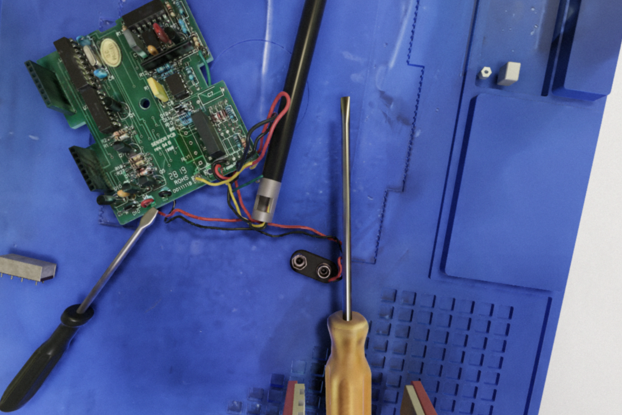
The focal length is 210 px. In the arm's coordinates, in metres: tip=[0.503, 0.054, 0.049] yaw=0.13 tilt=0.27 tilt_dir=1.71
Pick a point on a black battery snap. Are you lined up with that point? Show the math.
Black battery snap: pixel (307, 267)
Going straight down, the gripper lands at: (347, 370)
Error right in the picture: about -0.020 m
Error up in the picture: about 0.053 m
Picture right, in the arm's axes = (cos(yaw), sin(yaw)) = (cos(0.13), sin(0.13)) = (0.992, 0.130)
Picture up, in the arm's axes = (-sin(yaw), cos(yaw)) = (-0.130, 0.992)
Move = error right * picture right + error up * picture up = -0.020 * (0.992, 0.130) + 0.053 * (-0.130, 0.992) = (-0.027, 0.050) m
New position = tip + move = (0.503, 0.054) + (-0.027, 0.050) = (0.476, 0.104) m
Length of the move = sqrt((-0.027)^2 + 0.050^2) = 0.057 m
Lined up (within 0.02 m)? 0.057 >= 0.02, so no
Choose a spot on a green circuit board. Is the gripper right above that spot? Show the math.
Green circuit board: pixel (130, 135)
Going straight down, the gripper lands at: (347, 370)
Error right in the picture: about -0.103 m
Error up in the picture: about 0.116 m
Picture right, in the arm's axes = (cos(yaw), sin(yaw)) = (cos(0.13), sin(0.13)) = (0.992, 0.130)
Picture up, in the arm's axes = (-sin(yaw), cos(yaw)) = (-0.130, 0.992)
Move = error right * picture right + error up * picture up = -0.103 * (0.992, 0.130) + 0.116 * (-0.130, 0.992) = (-0.117, 0.102) m
New position = tip + move = (0.503, 0.054) + (-0.117, 0.102) = (0.386, 0.156) m
Length of the move = sqrt((-0.117)^2 + 0.102^2) = 0.155 m
Lined up (within 0.02 m)? 0.155 >= 0.02, so no
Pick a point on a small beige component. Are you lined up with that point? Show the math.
Small beige component: pixel (29, 272)
Going straight down, the gripper lands at: (347, 370)
Error right in the picture: about -0.153 m
Error up in the picture: about 0.052 m
Picture right, in the arm's axes = (cos(yaw), sin(yaw)) = (cos(0.13), sin(0.13)) = (0.992, 0.130)
Picture up, in the arm's axes = (-sin(yaw), cos(yaw)) = (-0.130, 0.992)
Move = error right * picture right + error up * picture up = -0.153 * (0.992, 0.130) + 0.052 * (-0.130, 0.992) = (-0.159, 0.032) m
New position = tip + move = (0.503, 0.054) + (-0.159, 0.032) = (0.344, 0.086) m
Length of the move = sqrt((-0.159)^2 + 0.032^2) = 0.162 m
Lined up (within 0.02 m)? 0.162 >= 0.02, so no
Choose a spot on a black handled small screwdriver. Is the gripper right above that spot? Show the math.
Black handled small screwdriver: pixel (41, 361)
Going straight down, the gripper lands at: (347, 370)
Error right in the picture: about -0.144 m
Error up in the picture: about 0.012 m
Picture right, in the arm's axes = (cos(yaw), sin(yaw)) = (cos(0.13), sin(0.13)) = (0.992, 0.130)
Picture up, in the arm's axes = (-sin(yaw), cos(yaw)) = (-0.130, 0.992)
Move = error right * picture right + error up * picture up = -0.144 * (0.992, 0.130) + 0.012 * (-0.130, 0.992) = (-0.144, -0.007) m
New position = tip + move = (0.503, 0.054) + (-0.144, -0.007) = (0.359, 0.047) m
Length of the move = sqrt((-0.144)^2 + (-0.007)^2) = 0.144 m
Lined up (within 0.02 m)? 0.144 >= 0.02, so no
